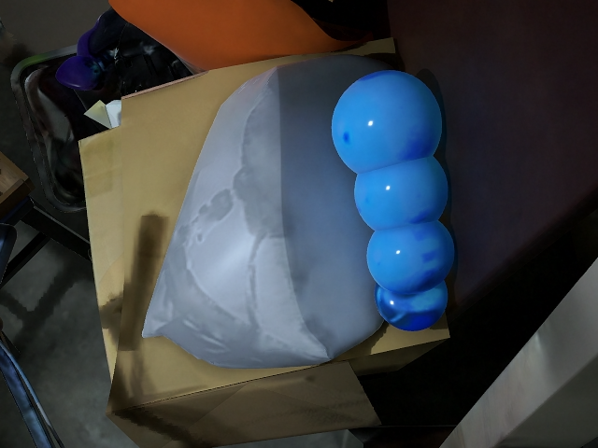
the depth at the blue inflatable at (406,199)? -> around 1138 millimetres
The spot at pixel (306,428) — depth? -> around 1290 millimetres
Can you measure the blue inflatable at (406,199) to the spot at pixel (270,231)? -> around 192 millimetres
How far is the spot at pixel (371,88) away from the spot at pixel (592,318)? -> around 569 millimetres
Does the spot at pixel (139,337) or the spot at pixel (474,116) sit farther from the camera? -> the spot at pixel (139,337)
In this picture, how far from the camera is the spot at pixel (225,402)? -> around 1248 millimetres
The spot at pixel (371,88) — depth? -> around 1130 millimetres
For the spot at pixel (270,231) and the spot at pixel (592,318), which is farther from the camera? -> the spot at pixel (270,231)
